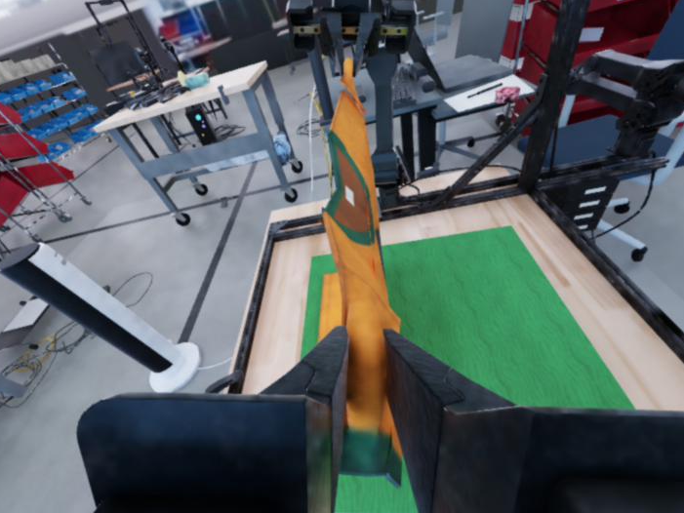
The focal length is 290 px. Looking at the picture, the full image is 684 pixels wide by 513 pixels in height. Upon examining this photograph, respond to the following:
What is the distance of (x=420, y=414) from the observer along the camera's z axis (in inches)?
2.63

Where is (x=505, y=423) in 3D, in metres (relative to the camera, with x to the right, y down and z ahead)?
(0.022, 0.022, 0.038)

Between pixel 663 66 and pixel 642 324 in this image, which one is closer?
pixel 642 324

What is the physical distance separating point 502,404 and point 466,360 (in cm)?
42.5

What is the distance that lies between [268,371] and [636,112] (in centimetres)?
100.5

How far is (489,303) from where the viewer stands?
19.39 inches

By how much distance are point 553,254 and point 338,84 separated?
4.127ft

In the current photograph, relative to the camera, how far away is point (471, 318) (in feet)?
1.57

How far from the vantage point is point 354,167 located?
34.1 cm

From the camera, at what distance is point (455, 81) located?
1190mm

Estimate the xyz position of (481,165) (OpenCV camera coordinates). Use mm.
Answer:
(347, -228, 740)

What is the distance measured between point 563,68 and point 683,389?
1.944ft

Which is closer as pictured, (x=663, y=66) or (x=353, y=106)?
(x=353, y=106)

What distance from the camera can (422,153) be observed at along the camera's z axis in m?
1.20

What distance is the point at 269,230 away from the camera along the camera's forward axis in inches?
35.18

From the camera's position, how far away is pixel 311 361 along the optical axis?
0.07 metres

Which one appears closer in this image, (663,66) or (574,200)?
(663,66)
